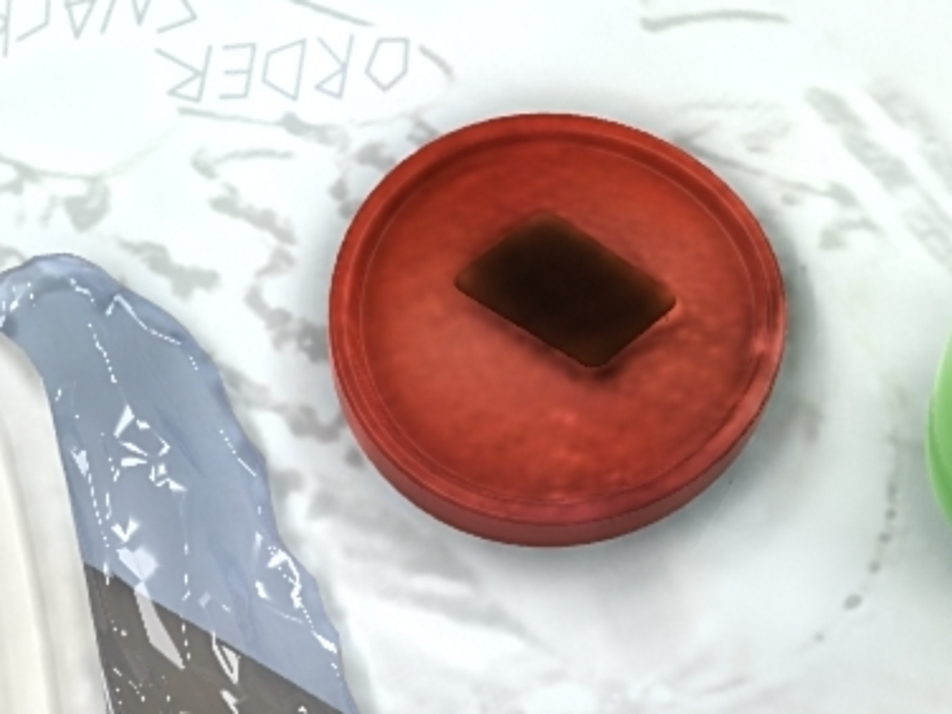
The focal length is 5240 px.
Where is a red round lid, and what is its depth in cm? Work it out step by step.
Position in the image: (651, 307)
Opposite edges: (329, 330), (786, 330)
Size in pixels = 786 - 329 = 457 px
Actual size ≈ 9.2 cm
Distance from the camera = focal length × actual size / size in pixels = 5240 × 9.2 / 457 = 105.5 cm
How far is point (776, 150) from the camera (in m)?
1.09
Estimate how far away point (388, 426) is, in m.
1.05
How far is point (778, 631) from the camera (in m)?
1.05
